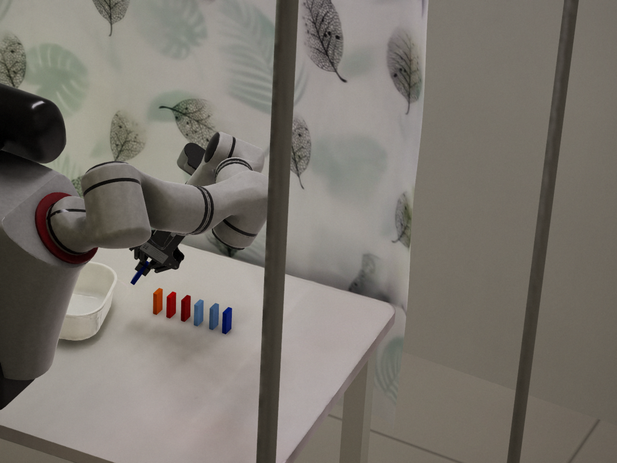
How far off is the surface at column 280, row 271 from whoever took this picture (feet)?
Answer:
Approx. 8.1 ft.
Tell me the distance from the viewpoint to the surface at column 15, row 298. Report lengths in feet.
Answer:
Approx. 9.9 ft.
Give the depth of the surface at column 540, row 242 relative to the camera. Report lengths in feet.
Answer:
Approx. 12.2 ft.
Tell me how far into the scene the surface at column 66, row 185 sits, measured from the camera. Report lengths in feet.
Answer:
Approx. 10.1 ft.
